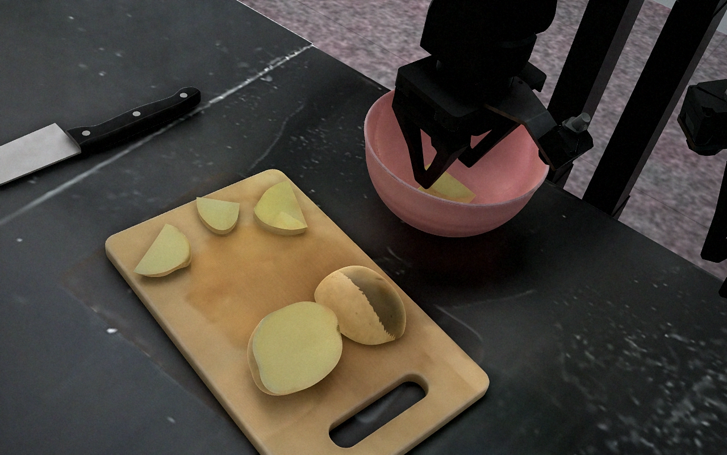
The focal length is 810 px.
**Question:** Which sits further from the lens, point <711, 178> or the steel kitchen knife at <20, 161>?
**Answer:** point <711, 178>

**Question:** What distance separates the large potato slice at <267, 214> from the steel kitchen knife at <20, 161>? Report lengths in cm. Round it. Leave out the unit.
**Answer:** 20

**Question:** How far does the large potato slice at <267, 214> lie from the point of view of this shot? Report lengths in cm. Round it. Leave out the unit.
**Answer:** 63

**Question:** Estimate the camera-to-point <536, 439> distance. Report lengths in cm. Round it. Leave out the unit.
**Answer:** 55

